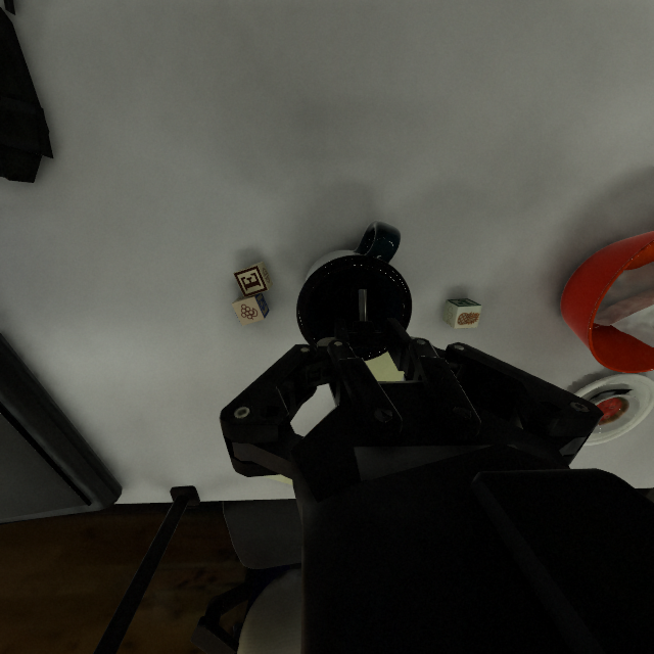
- What distance is the wooden block at (249, 313) from the camera at? Report lengths in centimeters. Tell me briefly.
- Somewhere near 26.8 centimetres.
- What distance is the spot at (146, 317) from the camera at? Report lengths in centimeters. Tell me briefly.
- Somewhere near 29.8 centimetres.
- What distance is the spot at (497, 626) from the camera at? Report lengths in centimeters. Tell me briefly.
- Somewhere near 2.6 centimetres.
